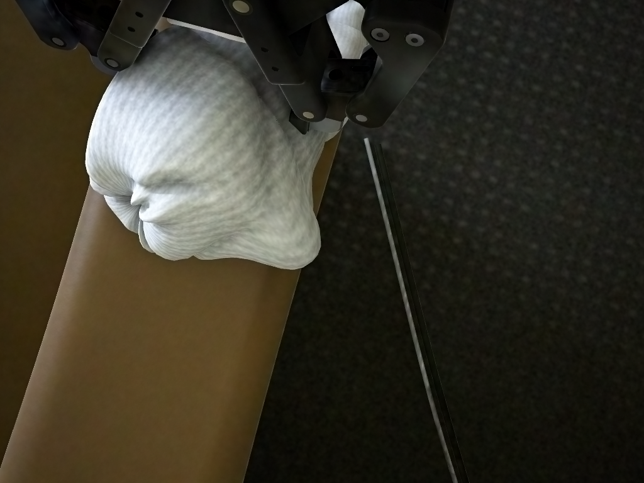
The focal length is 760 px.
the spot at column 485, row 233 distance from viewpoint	1092 mm
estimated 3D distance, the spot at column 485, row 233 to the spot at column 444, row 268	80 mm
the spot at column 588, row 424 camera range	1084 mm
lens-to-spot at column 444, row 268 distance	1080 mm
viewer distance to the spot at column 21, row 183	567 mm
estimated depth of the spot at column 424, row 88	1102 mm
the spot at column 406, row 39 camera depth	214 mm
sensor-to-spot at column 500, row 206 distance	1099 mm
